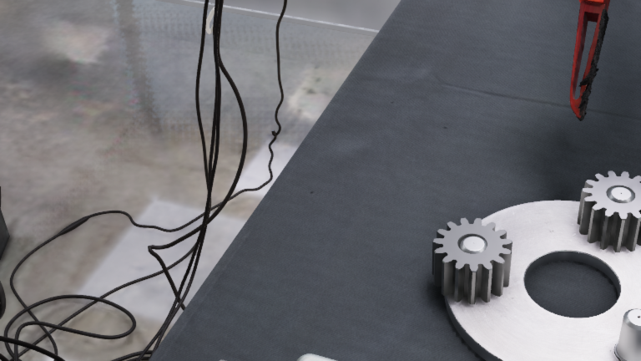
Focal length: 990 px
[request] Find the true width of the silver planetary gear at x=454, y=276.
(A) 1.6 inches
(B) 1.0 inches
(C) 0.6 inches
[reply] (A) 1.6 inches
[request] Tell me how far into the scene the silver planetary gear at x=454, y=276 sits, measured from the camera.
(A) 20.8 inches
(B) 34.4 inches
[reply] (A) 20.8 inches
